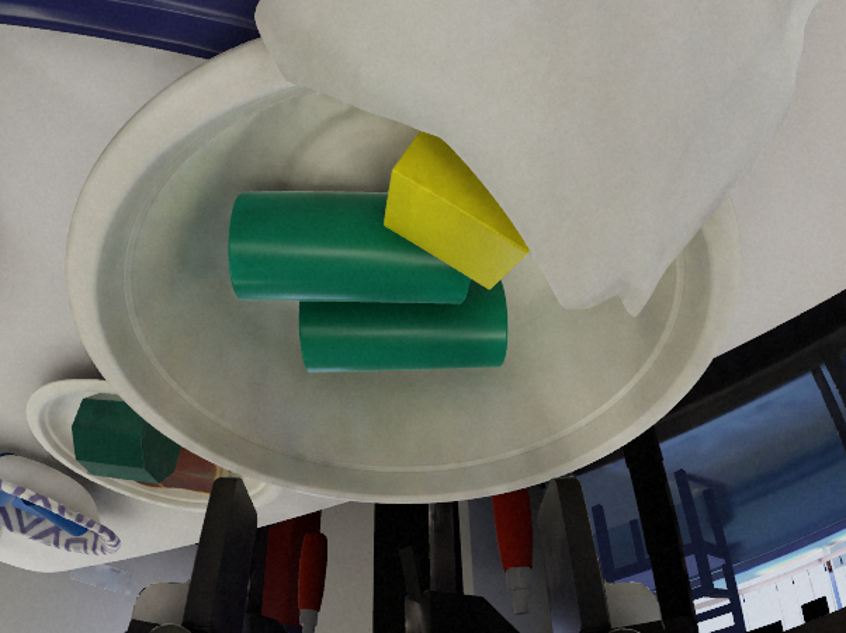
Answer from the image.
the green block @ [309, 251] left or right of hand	Left
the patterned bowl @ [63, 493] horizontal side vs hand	Left
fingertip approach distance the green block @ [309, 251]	3.3 centimeters
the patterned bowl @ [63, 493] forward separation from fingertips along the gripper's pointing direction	7.7 centimeters
